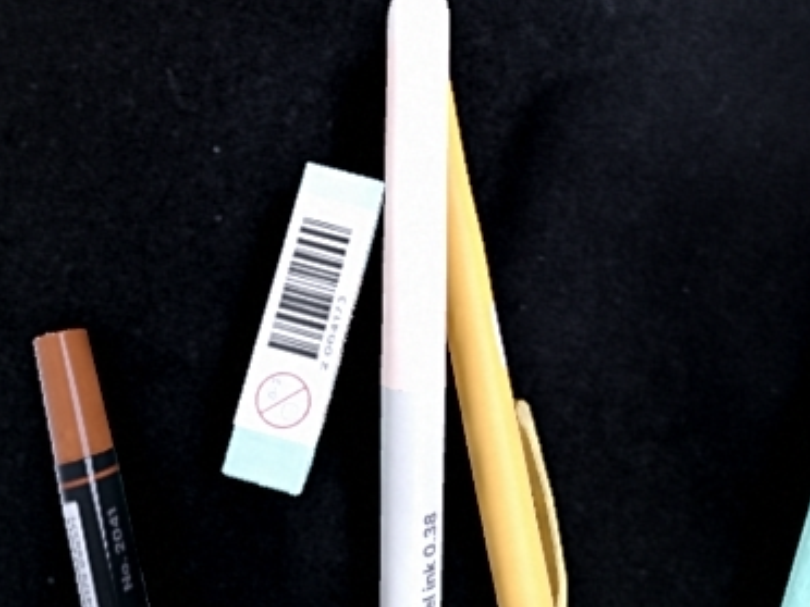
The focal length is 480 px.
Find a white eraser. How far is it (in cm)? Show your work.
Position in the image: (305, 370)
Endpoints: (261, 485), (348, 174)
Apparent size = sqrt((348 - 261)^2 + (485 - 174)^2) = 323 px
Actual size ≈ 5.9 cm
Distance from the camera = focal length * actual size / apparent size = 480 * 5.9 / 323 = 8.8 cm
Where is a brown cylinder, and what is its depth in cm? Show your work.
Position in the image: (77, 401)
Endpoints: (59, 330), (84, 456)
Apparent size = sqrt((84 - 59)^2 + (456 - 330)^2) = 128 px
Actual size ≈ 2.5 cm
Distance from the camera = focal length * actual size / apparent size = 480 * 2.5 / 128 = 9.4 cm
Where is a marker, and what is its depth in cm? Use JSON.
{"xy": [88, 488], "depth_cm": 9.1}
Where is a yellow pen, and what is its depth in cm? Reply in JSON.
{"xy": [543, 579], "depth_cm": 8.9}
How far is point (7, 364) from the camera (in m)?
0.103
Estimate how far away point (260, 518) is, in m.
0.100
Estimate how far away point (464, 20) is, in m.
0.107
